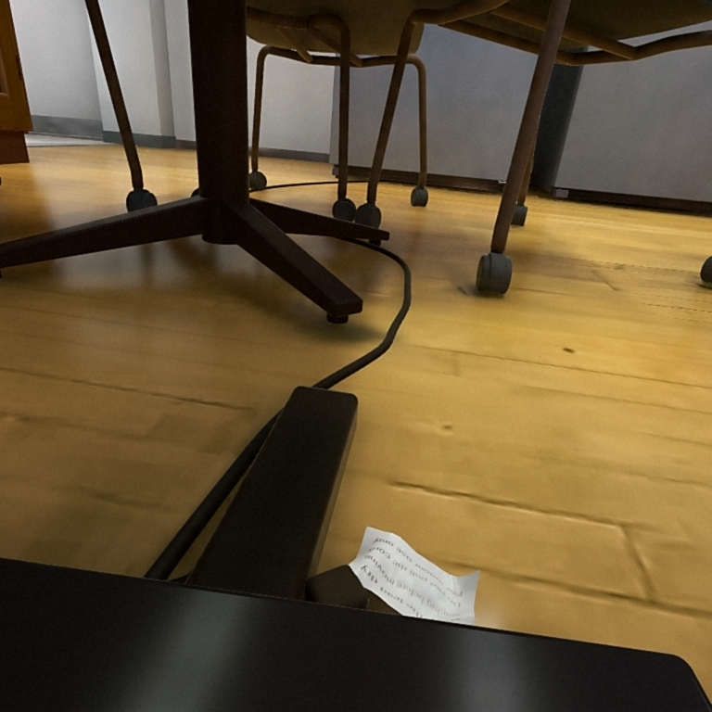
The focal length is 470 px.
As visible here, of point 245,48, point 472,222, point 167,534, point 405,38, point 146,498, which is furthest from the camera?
point 472,222

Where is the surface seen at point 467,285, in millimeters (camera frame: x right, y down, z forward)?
(178, -113, 746)

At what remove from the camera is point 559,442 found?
369 millimetres

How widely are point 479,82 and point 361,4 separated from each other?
108.9 centimetres

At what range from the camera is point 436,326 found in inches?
22.51

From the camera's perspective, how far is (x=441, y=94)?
189.1cm

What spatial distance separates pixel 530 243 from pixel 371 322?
700mm

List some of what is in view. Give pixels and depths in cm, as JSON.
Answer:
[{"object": "chair", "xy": [525, 28], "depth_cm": 85.4}]

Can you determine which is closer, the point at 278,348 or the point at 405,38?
the point at 278,348

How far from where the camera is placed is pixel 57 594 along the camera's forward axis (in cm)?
12.8

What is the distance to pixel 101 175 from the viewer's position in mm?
1574

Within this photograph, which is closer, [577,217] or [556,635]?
[556,635]

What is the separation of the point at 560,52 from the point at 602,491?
0.94m

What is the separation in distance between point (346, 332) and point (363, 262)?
1.039 feet

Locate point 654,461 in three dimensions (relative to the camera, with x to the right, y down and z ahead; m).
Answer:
(0.228, 0.080, 0.357)

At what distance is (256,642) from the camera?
0.394ft

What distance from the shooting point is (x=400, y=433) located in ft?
1.19

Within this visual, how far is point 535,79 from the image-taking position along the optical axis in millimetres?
619
